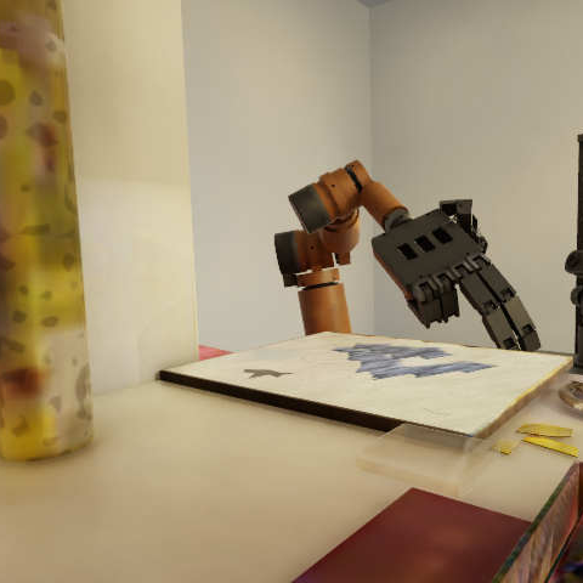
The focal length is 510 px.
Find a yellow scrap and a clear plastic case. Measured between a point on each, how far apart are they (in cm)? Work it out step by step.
Yellow scrap: pixel (542, 431), depth ≈ 27.2 cm
Clear plastic case: pixel (402, 462), depth ≈ 21.8 cm
Difference across the image ≈ 7.8 cm
Depth difference = 27.2 − 21.8 = 5.4 cm
Total distance = √(difference across the image² + depth difference²) = √(7.8² + 5.4²) = 9.5 cm
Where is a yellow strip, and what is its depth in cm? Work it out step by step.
Pixel: (532, 437)
Edge pixels: (525, 437), (578, 453)
Size in pixels = √((578 − 525)² + (453 − 437)²) = 55 px
Actual size ≈ 2.7 cm
Depth = focal length × actual size / size in pixels = 510 × 2.7 / 55 = 25.0 cm
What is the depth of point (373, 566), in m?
0.153
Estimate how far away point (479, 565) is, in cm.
15.3
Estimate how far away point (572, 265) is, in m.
0.927
